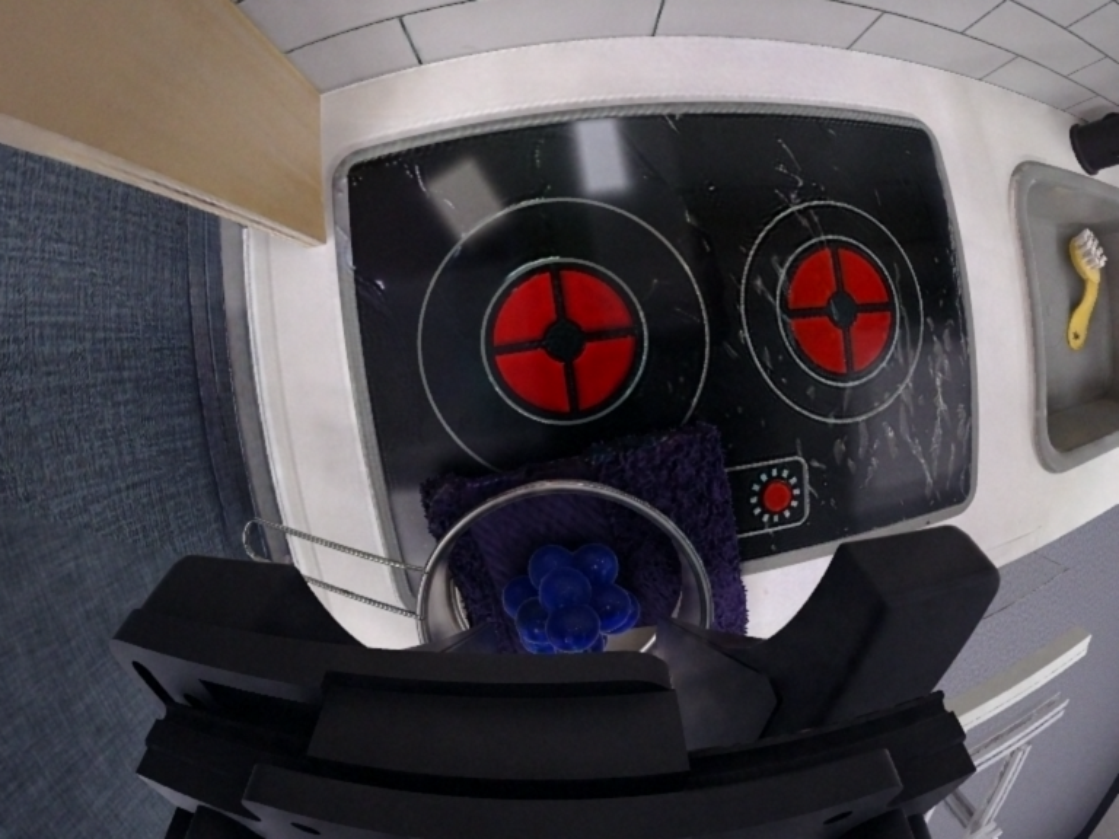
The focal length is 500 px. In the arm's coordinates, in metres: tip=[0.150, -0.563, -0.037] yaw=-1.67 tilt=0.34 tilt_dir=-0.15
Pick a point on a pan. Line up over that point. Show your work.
Pan: pixel (430, 606)
Going straight down, the gripper lands at: (575, 622)
Error right in the picture ≈ -0.049 m
Error up in the picture ≈ 0.007 m
Picture right, in the arm's axes = (cos(yaw), sin(yaw)) = (cos(-1.67), sin(-1.67)) = (-0.099, -0.995)
Picture up, in the arm's axes = (-sin(yaw), cos(yaw)) = (0.995, -0.099)
Move = error right × picture right + error up × picture up = -0.049 × (-0.099, -0.995) + 0.007 × (0.995, -0.099) = (0.012, 0.048) m
Target = tip + move = (0.150, -0.563) + (0.012, 0.048) = (0.162, -0.515) m
Length of the move = √(0.012² + 0.048²) = 0.049 m
Lined up before moving (within 0.02 m)? 0.049 ≥ 0.02, so no
